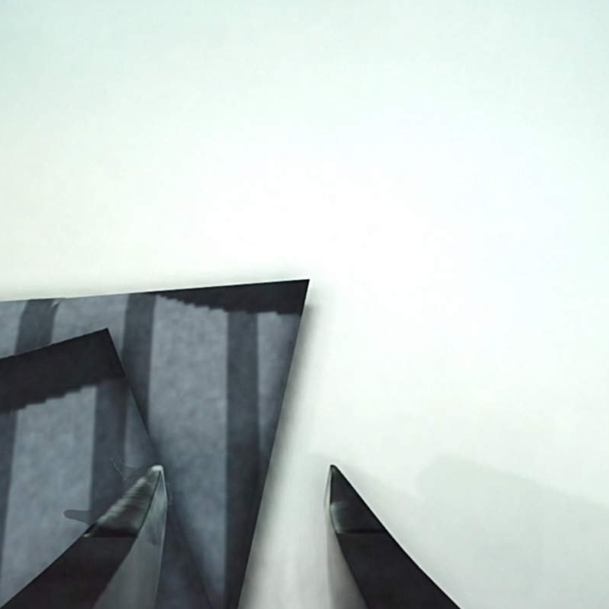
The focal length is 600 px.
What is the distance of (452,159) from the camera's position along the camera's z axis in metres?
0.168

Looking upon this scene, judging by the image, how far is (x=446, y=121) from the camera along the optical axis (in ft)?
0.569

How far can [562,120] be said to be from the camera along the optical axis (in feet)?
0.558

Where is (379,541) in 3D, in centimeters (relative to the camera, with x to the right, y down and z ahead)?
(1.1, 3.5, 8.9)

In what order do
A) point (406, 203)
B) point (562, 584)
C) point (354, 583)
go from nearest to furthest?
point (354, 583) < point (562, 584) < point (406, 203)

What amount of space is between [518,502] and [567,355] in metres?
0.037

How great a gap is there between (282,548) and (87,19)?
0.597 feet

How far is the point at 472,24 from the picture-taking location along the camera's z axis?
18.7cm

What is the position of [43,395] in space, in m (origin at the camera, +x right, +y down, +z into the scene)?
(-0.061, 0.021, 0.136)

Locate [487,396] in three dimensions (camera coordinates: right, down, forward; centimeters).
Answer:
(4.3, 2.2, 14.2)

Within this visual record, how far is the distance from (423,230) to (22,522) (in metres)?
0.119

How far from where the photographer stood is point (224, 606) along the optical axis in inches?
4.69

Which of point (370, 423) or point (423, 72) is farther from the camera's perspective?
point (423, 72)

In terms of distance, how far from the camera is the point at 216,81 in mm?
187

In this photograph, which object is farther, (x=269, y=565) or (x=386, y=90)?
(x=386, y=90)

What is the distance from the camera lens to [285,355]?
139mm

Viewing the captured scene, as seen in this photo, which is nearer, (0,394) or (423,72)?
(0,394)

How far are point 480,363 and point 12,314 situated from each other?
11.8 centimetres

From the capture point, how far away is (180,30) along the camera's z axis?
0.645 ft

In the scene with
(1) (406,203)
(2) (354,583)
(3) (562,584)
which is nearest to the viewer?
(2) (354,583)

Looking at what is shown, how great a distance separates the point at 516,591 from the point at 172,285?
0.108 meters

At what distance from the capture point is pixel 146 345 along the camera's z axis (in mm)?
143

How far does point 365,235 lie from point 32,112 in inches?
4.56
